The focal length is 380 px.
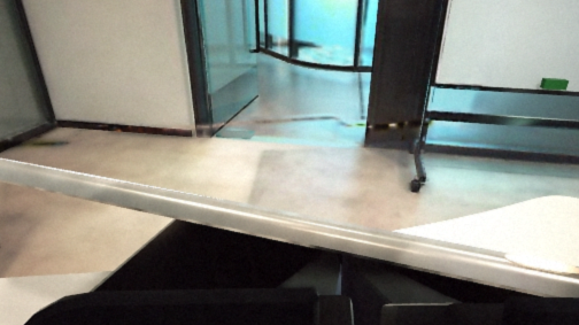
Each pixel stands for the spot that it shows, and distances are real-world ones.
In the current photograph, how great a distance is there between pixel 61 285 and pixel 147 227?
133.3 cm

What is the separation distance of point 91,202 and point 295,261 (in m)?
1.69

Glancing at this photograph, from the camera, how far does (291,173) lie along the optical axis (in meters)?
1.97

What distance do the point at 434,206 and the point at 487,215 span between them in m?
1.41

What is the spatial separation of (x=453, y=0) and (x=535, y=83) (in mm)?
548

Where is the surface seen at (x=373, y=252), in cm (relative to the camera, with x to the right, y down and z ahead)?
(1.8, 1.9, 7.8)

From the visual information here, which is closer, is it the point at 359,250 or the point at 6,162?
the point at 359,250

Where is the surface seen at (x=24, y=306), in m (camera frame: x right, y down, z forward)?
(-0.175, 0.096, 0.254)

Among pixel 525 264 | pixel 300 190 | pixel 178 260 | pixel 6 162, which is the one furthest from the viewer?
pixel 300 190

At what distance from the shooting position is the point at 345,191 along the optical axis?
1.80 meters

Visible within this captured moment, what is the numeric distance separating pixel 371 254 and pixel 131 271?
0.23 meters

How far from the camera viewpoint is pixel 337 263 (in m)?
0.09

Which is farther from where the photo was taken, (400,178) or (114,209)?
(400,178)

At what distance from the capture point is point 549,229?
329 millimetres

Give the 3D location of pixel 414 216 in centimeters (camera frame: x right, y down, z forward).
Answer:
(54.1, 23.6, 159.3)

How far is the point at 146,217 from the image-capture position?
1597 mm

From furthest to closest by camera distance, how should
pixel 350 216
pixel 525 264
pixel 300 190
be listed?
pixel 300 190 → pixel 350 216 → pixel 525 264

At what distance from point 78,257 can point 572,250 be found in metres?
1.47

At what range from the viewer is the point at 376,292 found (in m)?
0.07

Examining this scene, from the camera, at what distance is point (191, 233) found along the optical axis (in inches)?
11.82

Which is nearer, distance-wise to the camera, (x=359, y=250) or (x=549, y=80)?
(x=359, y=250)

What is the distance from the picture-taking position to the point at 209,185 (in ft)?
6.08

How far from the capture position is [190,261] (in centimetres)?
27.0
